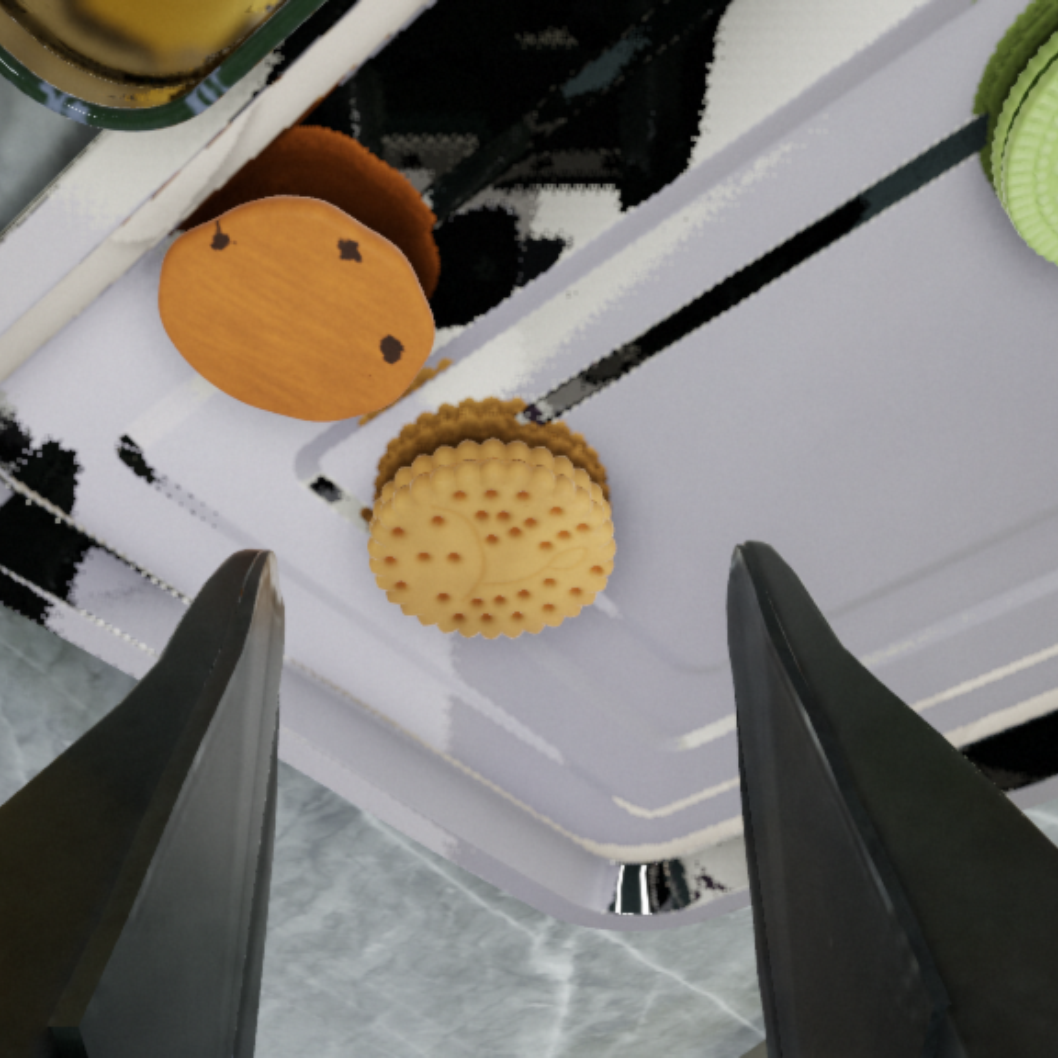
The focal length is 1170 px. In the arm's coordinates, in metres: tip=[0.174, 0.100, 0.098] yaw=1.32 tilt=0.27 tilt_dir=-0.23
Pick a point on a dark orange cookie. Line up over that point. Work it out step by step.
Dark orange cookie: pixel (318, 335)
Spot straight below the gripper: (508, 358)
Gap right in the picture ≈ -0.031 m
Gap up in the picture ≈ 0.015 m
Picture right, in the arm's axes = (cos(yaw), sin(yaw)) = (cos(1.32), sin(1.32)) = (0.248, 0.969)
Picture up, in the arm's axes = (-sin(yaw), cos(yaw)) = (-0.969, 0.248)
Move = gap right × picture right + gap up × picture up = -0.031 × (0.248, 0.969) + 0.015 × (-0.969, 0.248) = (-0.022, -0.026) m
Target = tip + move = (0.174, 0.100) + (-0.022, -0.026) = (0.152, 0.074) m
Distance to move = √((-0.022)² + (-0.026)²) = 0.034 m
Lined up before the move (within 0.02 m)? 0.034 ≥ 0.02, so no
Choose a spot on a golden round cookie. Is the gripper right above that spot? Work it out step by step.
Golden round cookie: pixel (489, 568)
Spot straight below the gripper: (508, 358)
Gap right in the picture ≈ -0.004 m
Gap up in the picture ≈ -0.041 m
Picture right, in the arm's axes = (cos(yaw), sin(yaw)) = (cos(1.32), sin(1.32)) = (0.248, 0.969)
Picture up, in the arm's axes = (-sin(yaw), cos(yaw)) = (-0.969, 0.248)
Move = gap right × picture right + gap up × picture up = -0.004 × (0.248, 0.969) + (-0.041) × (-0.969, 0.248) = (0.039, -0.014) m
Target = tip + move = (0.174, 0.100) + (0.039, -0.014) = (0.213, 0.086) m
Distance to move = √(0.039² + (-0.014)²) = 0.041 m
Lined up (within 0.02 m)? 0.041 ≥ 0.02, so no
